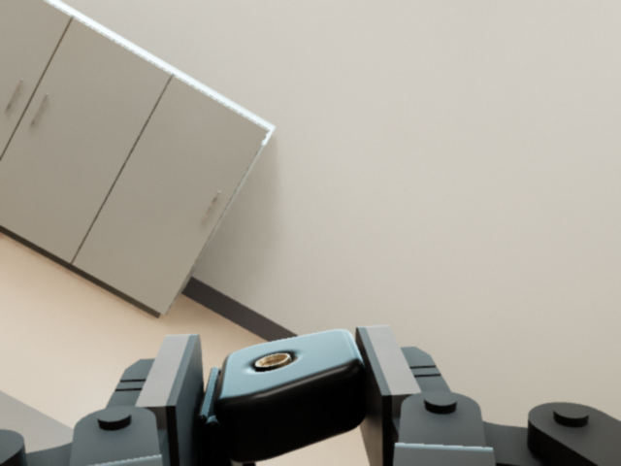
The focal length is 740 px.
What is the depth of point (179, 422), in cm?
12.4
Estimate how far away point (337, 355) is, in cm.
14.6
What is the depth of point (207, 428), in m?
0.14
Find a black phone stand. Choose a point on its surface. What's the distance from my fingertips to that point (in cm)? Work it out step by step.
Where the fingertips would meet: pixel (280, 385), depth ≈ 15.3 cm
Black phone stand: pixel (238, 419), depth ≈ 13.5 cm
Ahead = object depth − fingertip depth = 13.5 − 15.3 = -1.8 cm
Right of the fingertips ≈ -0.7 cm
Down from the fingertips ≈ 0.3 cm
Straight-line distance = √(ahead² + right² + down²) = √((-1.8)² + (-0.7)² + 0.3²) = 2.0 cm
